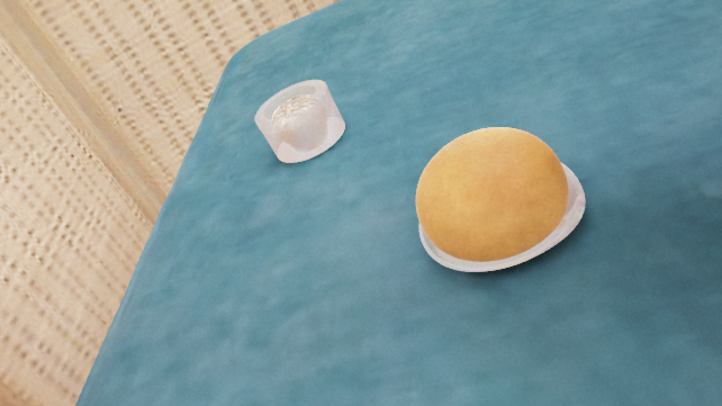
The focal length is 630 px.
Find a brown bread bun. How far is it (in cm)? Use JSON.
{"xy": [483, 214], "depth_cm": 29.1}
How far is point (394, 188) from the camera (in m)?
0.400
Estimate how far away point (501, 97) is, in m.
0.429
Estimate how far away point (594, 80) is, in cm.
39.9
